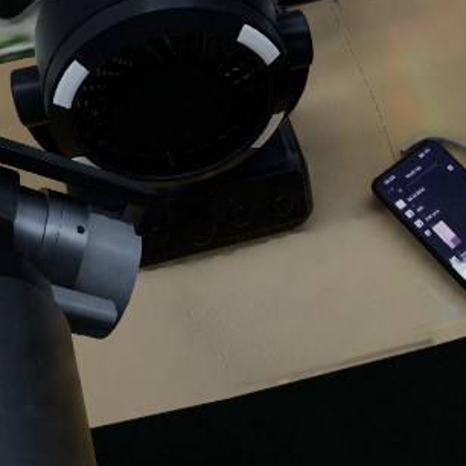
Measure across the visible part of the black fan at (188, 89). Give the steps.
Actual size ≈ 21.2 cm
Edge pixels: (28, 129), (313, 58)
Apparent size = √((313 − 28)² + (129 − 58)²) = 294 px
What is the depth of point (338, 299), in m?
0.729
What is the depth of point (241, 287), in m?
0.740
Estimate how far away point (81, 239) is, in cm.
39.3
